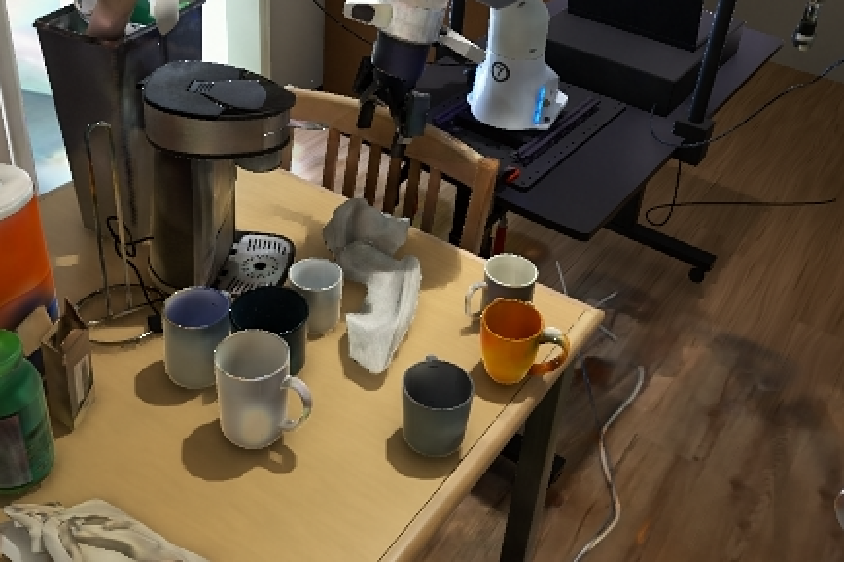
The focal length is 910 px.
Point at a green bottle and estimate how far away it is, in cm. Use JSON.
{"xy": [28, 444], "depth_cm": 101.8}
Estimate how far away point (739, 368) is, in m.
2.493
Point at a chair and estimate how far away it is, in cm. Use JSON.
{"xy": [444, 160], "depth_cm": 163.5}
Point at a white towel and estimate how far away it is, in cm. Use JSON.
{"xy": [368, 226], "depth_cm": 146.8}
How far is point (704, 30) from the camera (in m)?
2.163
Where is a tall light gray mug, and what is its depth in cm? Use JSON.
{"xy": [240, 372], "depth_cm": 115.5}
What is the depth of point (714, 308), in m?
2.707
